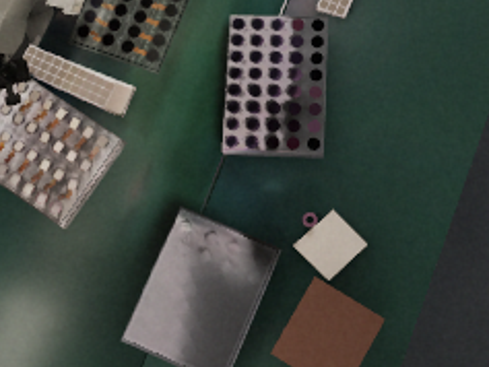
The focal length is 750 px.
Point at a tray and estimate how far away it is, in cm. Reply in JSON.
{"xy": [29, 159], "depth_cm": 234.8}
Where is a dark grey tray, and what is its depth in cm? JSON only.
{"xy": [145, 25], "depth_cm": 244.4}
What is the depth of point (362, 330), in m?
2.056
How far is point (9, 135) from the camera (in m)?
2.369
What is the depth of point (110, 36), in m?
2.448
